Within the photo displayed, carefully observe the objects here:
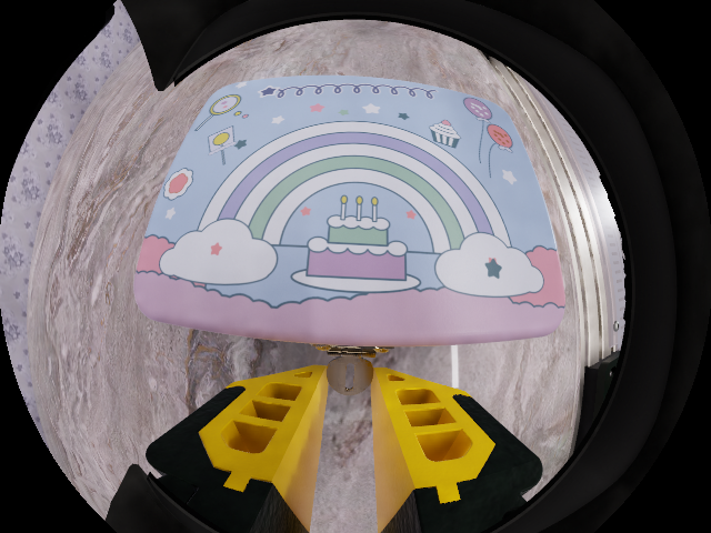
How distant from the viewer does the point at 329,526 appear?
0.373 feet

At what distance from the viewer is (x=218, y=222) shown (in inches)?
2.91

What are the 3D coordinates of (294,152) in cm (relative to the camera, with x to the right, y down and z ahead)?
(-2.3, -4.2, 8.3)

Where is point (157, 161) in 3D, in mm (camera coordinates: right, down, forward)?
(-193, -102, 170)

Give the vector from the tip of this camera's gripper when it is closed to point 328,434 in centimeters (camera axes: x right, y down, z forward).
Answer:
(-1.5, 6.6, 4.4)

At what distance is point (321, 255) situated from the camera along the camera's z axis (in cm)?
7.2

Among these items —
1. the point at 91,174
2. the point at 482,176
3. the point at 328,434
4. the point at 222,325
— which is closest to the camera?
the point at 222,325

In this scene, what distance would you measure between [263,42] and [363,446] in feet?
1.45

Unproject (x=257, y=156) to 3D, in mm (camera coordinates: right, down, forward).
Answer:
(-38, -42, 82)

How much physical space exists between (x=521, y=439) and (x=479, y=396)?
70 millimetres

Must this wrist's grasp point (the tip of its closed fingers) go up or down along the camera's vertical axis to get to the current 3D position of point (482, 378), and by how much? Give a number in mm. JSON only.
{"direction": "down", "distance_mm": 35}

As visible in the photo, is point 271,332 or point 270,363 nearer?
point 271,332

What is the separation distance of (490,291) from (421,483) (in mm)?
61

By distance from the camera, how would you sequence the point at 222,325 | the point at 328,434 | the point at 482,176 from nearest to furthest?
the point at 222,325
the point at 482,176
the point at 328,434

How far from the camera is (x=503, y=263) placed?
0.07 meters

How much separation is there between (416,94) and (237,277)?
0.11m

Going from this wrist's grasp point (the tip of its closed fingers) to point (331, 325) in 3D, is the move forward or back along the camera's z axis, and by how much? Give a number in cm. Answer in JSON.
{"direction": "back", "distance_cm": 2.4}

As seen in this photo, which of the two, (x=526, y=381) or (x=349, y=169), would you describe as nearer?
(x=349, y=169)

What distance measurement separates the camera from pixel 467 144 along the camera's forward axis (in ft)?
0.29

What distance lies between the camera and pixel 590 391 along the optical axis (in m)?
0.14

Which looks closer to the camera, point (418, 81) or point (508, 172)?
point (508, 172)

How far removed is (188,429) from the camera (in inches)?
1.37

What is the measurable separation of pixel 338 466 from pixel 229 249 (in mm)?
155

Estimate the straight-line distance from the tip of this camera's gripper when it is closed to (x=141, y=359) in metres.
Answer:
0.18

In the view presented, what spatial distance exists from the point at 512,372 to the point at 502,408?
2.8cm

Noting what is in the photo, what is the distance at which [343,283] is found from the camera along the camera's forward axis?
7.0 cm

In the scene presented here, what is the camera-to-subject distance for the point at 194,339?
0.14m
